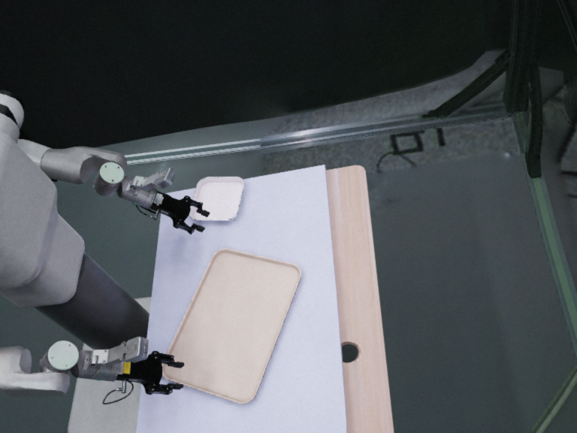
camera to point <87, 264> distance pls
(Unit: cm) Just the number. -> 137
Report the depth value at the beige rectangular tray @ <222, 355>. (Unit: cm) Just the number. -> 143
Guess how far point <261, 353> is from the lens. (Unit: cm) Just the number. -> 141
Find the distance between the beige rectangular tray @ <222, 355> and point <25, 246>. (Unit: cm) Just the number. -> 54
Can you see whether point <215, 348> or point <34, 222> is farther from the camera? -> point <215, 348>
